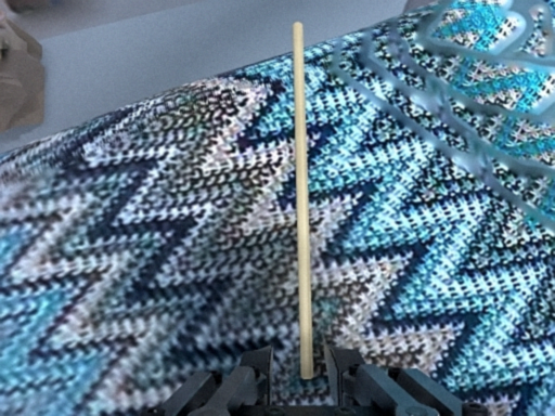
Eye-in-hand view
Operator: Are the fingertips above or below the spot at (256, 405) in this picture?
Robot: above
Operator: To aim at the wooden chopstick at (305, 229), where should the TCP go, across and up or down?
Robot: 0.004 m to the right, then 0.058 m up
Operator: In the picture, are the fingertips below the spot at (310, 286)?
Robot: yes
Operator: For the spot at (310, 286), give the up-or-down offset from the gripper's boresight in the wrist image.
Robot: 0.028 m up
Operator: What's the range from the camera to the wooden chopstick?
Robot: 0.241 m
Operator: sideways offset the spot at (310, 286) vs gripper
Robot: 0.007 m to the right
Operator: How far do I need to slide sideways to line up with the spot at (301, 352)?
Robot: 0.002 m to the right
